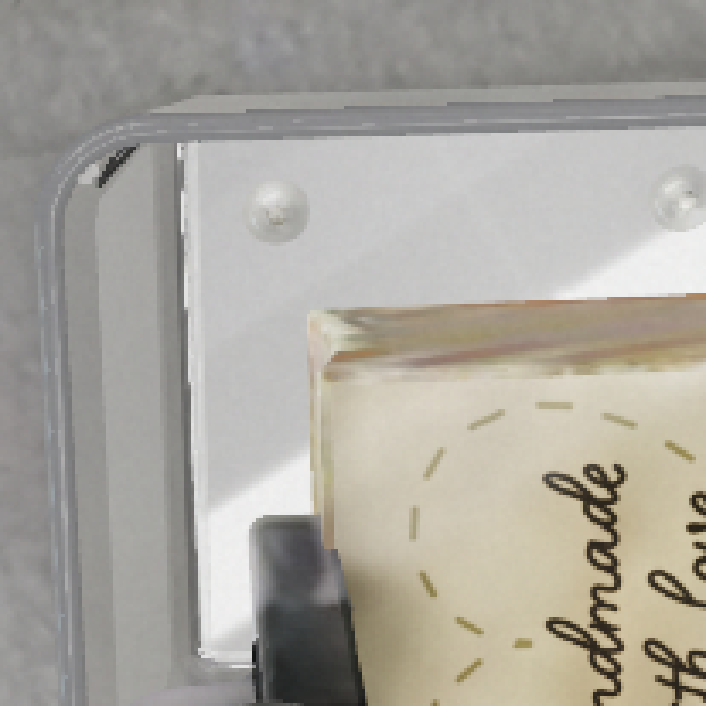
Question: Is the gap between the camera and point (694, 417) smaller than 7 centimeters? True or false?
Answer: false

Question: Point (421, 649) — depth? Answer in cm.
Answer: It's 15.8 centimeters away.

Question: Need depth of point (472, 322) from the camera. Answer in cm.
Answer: Somewhere near 16.3 centimeters.

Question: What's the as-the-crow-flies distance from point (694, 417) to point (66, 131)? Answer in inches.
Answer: They're about 4.4 inches apart.

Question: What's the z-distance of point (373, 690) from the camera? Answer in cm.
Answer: Maybe 15.9 centimeters.

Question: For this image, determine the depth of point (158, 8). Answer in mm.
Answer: Point (158, 8) sits about 235 millimeters away.

